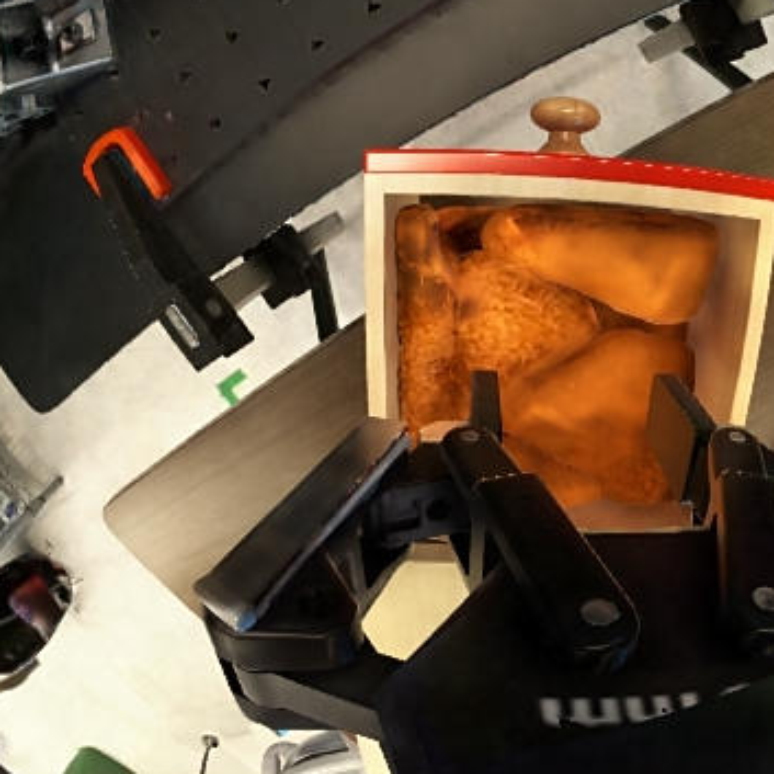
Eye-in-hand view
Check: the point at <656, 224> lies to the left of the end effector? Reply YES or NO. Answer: NO.
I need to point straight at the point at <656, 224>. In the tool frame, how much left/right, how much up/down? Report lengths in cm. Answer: It's 2.6 cm right and 4.9 cm up in the gripper's frame.
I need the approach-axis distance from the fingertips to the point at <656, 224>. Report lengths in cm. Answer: Around 2.2 cm forward.
